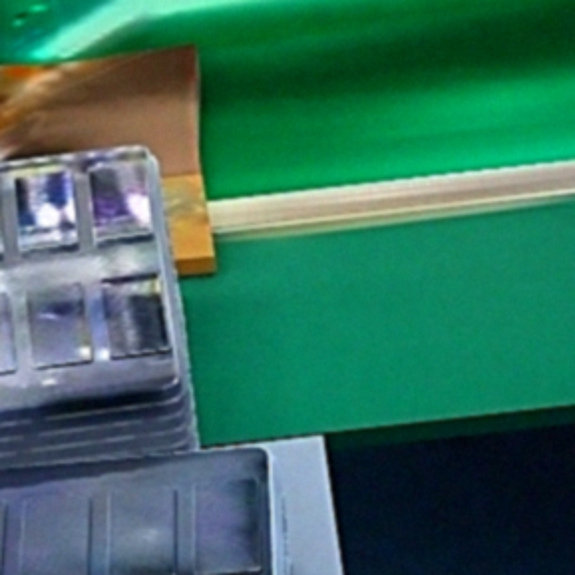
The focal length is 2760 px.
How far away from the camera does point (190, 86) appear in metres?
3.012

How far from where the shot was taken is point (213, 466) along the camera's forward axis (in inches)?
92.96

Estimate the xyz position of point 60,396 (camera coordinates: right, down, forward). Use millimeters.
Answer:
(-194, 93, 2356)

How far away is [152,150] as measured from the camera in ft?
9.574

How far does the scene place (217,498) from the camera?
2323 millimetres

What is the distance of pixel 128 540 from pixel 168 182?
65.1 cm

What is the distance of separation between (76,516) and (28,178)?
0.402 meters

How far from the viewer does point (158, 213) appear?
2.559 meters

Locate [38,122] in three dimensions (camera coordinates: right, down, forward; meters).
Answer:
(-0.269, -0.178, 2.988)

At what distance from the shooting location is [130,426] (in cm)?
237.6

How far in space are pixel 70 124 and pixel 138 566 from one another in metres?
0.824

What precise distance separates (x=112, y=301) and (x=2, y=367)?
12.1 cm

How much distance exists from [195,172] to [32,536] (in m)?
0.664

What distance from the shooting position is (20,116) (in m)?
2.999

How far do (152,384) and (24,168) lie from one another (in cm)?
35.3

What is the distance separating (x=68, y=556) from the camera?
228.7 centimetres

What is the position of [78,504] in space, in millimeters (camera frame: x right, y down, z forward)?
(-177, 184, 2335)

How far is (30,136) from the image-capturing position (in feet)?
9.738
